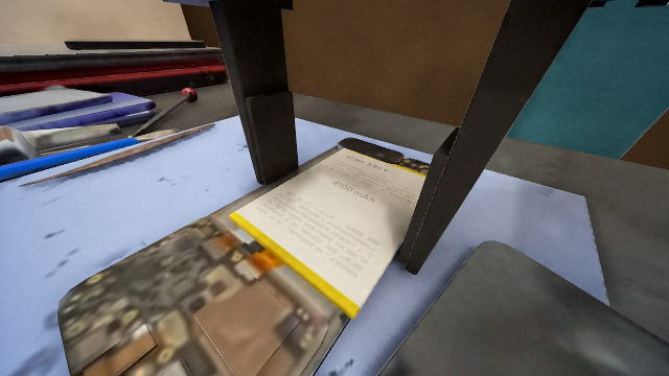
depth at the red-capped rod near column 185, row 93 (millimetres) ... 243
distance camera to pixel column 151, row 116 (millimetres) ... 196
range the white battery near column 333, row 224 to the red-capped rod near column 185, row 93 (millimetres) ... 270
